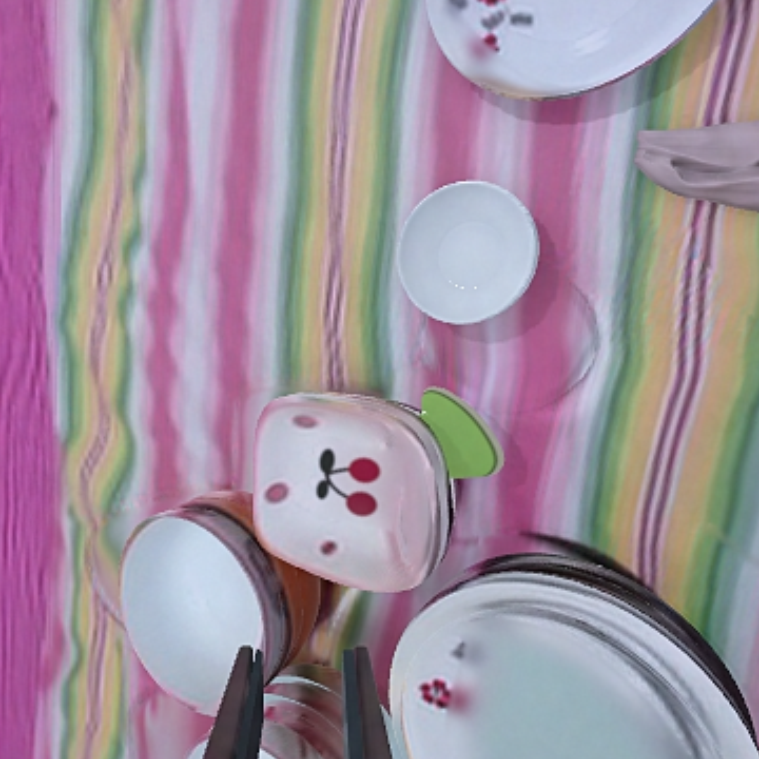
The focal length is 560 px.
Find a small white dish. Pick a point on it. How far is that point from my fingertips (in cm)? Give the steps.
Where the fingertips would meet: pixel (303, 684), depth ≈ 15.6 cm
Small white dish: pixel (450, 266), depth ≈ 33.4 cm
Forward = object depth - fingertip depth = 33.4 - 15.6 = 17.8 cm
Right of the fingertips ≈ 8.1 cm
Down from the fingertips ≈ -14.5 cm
Total distance = √(forward² + right² + down²) = √(17.8² + 8.1² + (-14.5)²) = 24.3 cm
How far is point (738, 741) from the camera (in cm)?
24.8
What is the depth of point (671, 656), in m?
0.26
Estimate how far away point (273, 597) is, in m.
0.34
